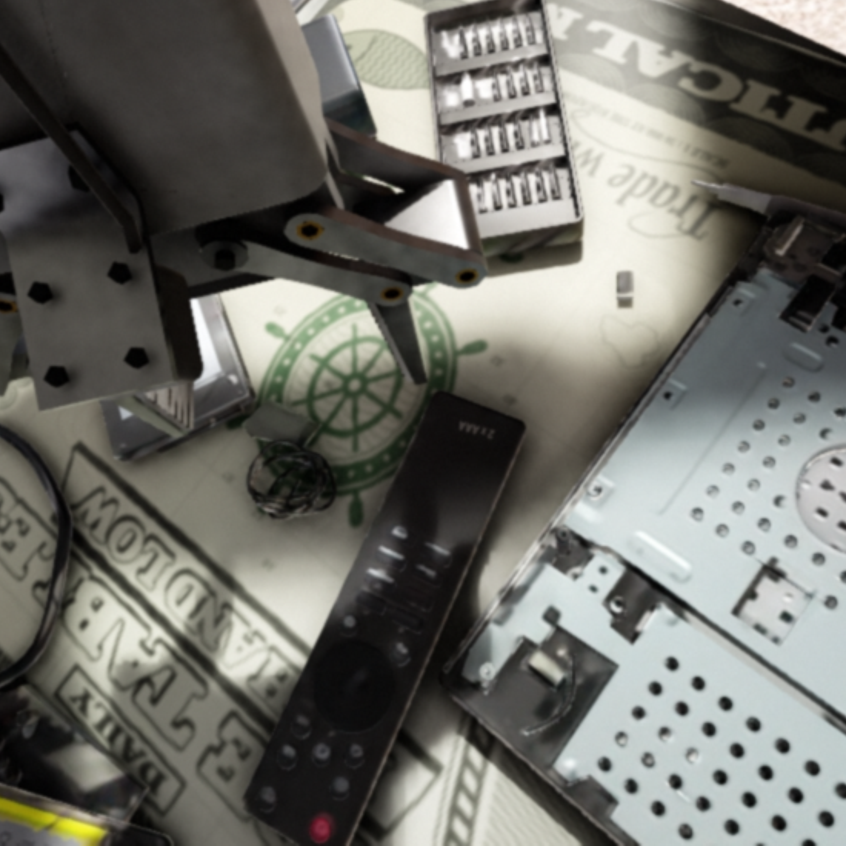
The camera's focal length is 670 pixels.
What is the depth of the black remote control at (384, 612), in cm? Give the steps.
Physical size ≈ 17.4 cm
Endpoints: (287, 839), (475, 403)
Size in pixels = √((475 - 287)² + (839 - 403)²) = 475 px
Depth = focal length · physical size / size in pixels = 670 · 17.4 / 475 = 24.5 cm
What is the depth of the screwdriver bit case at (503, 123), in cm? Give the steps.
Physical size ≈ 6.4 cm
Endpoints: (434, 136), (565, 113)
Size in pixels = √((565 - 434)² + (136 - 113)²) = 133 px
Depth = focal length · physical size / size in pixels = 670 · 6.4 / 133 = 32.2 cm
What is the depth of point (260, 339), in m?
0.328
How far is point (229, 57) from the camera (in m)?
0.106
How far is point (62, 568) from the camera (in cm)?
30.1
